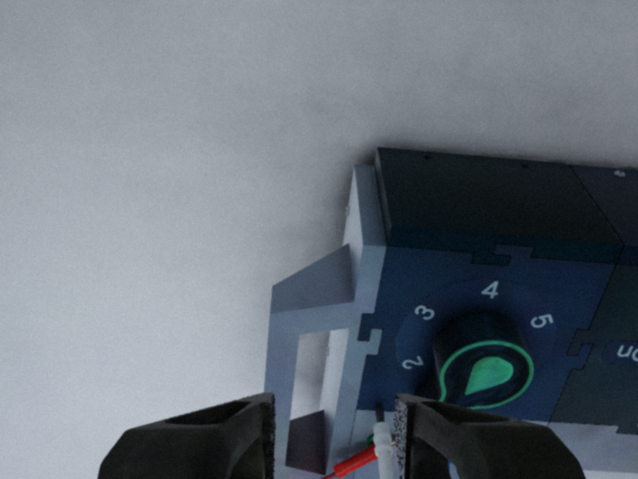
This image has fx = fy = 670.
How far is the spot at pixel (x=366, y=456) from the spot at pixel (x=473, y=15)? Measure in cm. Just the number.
22.2

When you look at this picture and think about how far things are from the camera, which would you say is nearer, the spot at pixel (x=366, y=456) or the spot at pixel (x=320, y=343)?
spot at pixel (x=366, y=456)

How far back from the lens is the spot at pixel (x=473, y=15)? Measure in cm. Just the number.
30.7

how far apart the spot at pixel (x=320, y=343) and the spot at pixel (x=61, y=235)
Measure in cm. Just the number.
16.6

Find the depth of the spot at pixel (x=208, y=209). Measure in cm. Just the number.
36.4

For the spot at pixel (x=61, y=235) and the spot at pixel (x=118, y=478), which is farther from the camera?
spot at pixel (x=61, y=235)

